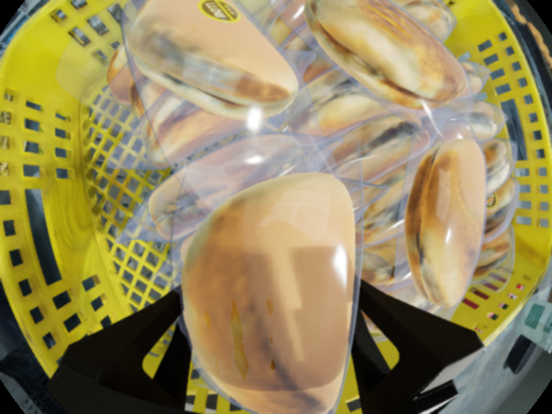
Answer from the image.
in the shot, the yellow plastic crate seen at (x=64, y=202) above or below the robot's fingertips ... Above.
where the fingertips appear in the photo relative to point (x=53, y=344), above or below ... Above.
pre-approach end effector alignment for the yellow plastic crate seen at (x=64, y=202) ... 222mm to the left, 20mm up.
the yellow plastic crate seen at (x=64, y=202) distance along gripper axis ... 75mm.
